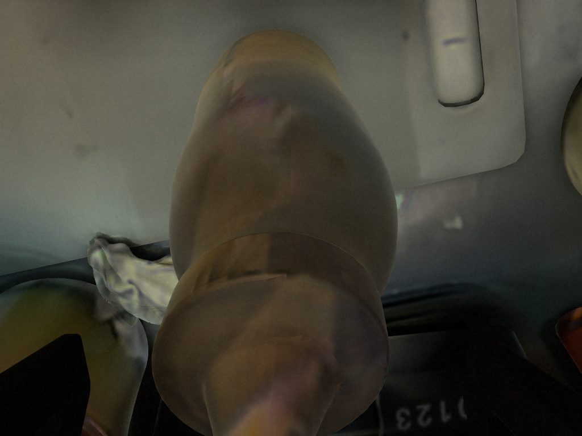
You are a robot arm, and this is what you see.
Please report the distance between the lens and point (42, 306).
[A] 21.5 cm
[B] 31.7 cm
[B] 31.7 cm
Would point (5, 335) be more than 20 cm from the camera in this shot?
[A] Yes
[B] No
[A] Yes
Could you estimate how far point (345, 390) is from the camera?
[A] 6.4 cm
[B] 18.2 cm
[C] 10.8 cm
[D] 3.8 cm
[C] 10.8 cm
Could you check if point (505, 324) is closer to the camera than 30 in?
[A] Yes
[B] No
[A] Yes
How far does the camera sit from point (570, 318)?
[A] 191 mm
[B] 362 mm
[B] 362 mm
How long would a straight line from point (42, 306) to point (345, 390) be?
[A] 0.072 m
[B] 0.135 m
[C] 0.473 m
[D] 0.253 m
[D] 0.253 m
